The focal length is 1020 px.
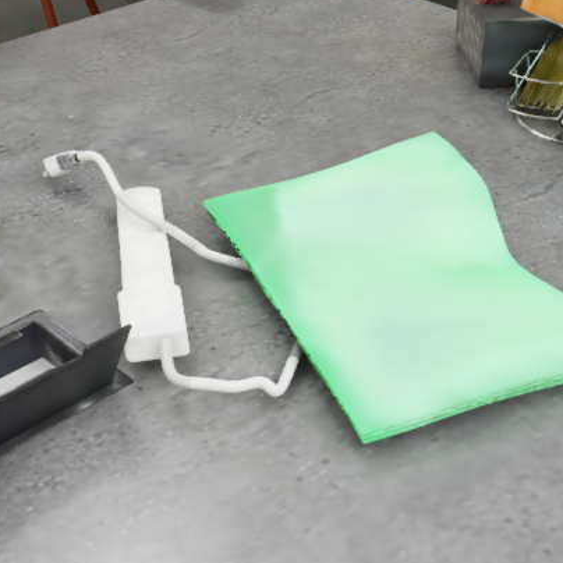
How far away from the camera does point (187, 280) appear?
888 mm

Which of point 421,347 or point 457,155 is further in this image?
point 457,155

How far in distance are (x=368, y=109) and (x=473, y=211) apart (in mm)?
302

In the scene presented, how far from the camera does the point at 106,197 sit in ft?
3.325

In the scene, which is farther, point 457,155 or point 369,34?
point 369,34

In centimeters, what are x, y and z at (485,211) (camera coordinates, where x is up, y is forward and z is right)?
(6.2, 90.5, 18.1)

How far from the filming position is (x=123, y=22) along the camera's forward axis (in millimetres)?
1409

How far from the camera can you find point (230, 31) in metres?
1.374

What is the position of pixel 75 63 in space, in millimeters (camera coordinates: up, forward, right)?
(273, 1296, -258)

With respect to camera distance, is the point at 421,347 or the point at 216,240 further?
the point at 216,240

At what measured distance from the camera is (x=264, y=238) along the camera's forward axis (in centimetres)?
88.1

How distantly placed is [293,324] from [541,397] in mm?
194

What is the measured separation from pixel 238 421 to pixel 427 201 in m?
0.294

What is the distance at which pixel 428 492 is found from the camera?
0.673 metres

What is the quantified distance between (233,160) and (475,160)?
0.826 feet

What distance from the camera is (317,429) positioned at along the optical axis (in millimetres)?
727

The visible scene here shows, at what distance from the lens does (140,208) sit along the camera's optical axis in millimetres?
902
